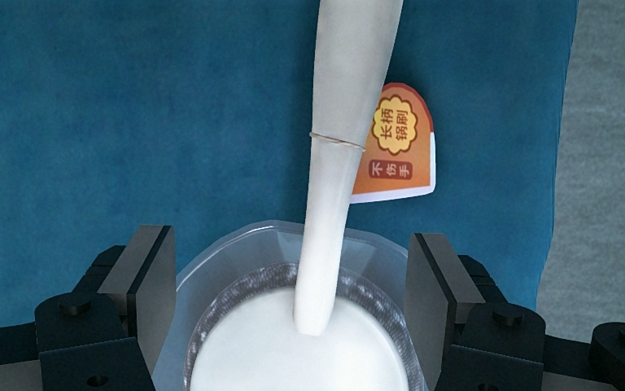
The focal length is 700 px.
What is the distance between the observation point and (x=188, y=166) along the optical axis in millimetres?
237

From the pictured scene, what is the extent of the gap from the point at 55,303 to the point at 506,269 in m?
0.17

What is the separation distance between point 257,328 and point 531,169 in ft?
0.35

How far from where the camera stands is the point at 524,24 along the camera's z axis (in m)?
0.22

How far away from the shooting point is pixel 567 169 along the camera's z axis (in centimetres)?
101.5

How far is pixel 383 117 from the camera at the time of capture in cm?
21.0

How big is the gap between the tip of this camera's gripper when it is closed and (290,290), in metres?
0.06

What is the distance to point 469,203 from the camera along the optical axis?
240 millimetres

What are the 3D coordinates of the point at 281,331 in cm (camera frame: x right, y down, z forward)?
(-0.9, 4.1, 21.1)

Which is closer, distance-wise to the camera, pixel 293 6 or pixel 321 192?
pixel 321 192

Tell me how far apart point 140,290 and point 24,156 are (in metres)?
0.14

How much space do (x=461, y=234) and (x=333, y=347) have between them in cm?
6.5

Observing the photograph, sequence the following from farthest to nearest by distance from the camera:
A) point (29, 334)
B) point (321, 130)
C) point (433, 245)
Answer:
point (321, 130), point (433, 245), point (29, 334)

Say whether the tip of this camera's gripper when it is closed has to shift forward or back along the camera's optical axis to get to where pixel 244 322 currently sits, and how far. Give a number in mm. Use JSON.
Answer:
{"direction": "forward", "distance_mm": 59}

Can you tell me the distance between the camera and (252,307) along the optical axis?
0.697ft

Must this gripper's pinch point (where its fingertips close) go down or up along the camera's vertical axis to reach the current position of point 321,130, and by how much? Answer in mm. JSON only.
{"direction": "up", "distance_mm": 35}

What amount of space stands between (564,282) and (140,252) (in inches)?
40.54

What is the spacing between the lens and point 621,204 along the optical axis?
3.381 ft

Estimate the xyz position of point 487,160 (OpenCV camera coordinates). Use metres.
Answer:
(0.059, -0.012, 0.236)

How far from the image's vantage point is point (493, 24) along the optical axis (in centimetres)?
22.3

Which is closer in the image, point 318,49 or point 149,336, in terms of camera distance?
point 149,336

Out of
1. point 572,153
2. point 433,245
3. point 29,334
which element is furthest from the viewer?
point 572,153

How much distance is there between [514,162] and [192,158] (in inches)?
4.30

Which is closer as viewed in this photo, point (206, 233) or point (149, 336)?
point (149, 336)

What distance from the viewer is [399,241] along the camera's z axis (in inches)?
9.63

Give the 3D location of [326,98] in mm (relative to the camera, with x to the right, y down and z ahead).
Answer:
(4, -25, 183)

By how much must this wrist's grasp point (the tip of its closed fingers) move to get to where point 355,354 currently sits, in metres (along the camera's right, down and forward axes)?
(0.017, 0.030, 0.056)
